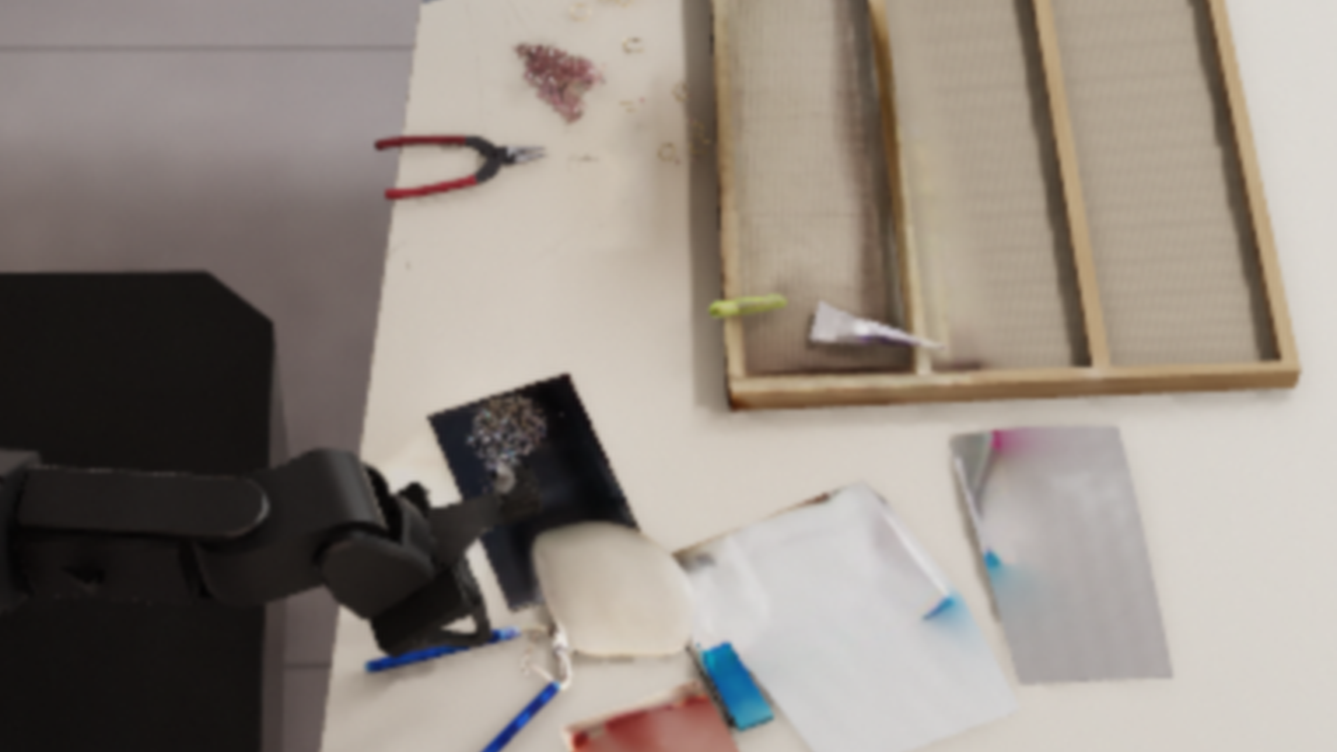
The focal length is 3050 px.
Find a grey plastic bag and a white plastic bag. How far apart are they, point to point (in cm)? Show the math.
Grey plastic bag: pixel (1072, 522), depth ≈ 211.9 cm
White plastic bag: pixel (883, 610), depth ≈ 207.6 cm
Offset across the image ≈ 14.6 cm
Depth offset = 211.9 - 207.6 = 4.3 cm
Total distance = sqrt(offset across the image^2 + depth offset^2) = sqrt(14.6^2 + 4.3^2) = 15.2 cm
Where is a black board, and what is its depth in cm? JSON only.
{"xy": [582, 480], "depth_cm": 212.0}
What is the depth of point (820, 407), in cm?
217.1
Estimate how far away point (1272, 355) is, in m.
2.219
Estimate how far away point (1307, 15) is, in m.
2.423
